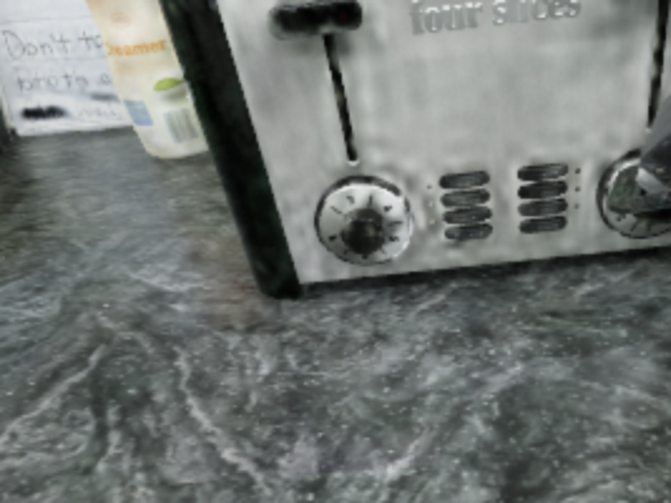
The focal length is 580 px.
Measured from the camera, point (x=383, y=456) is 9.0 in away.
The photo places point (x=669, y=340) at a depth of 9.5 in.
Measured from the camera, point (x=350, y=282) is 13.1 in away.
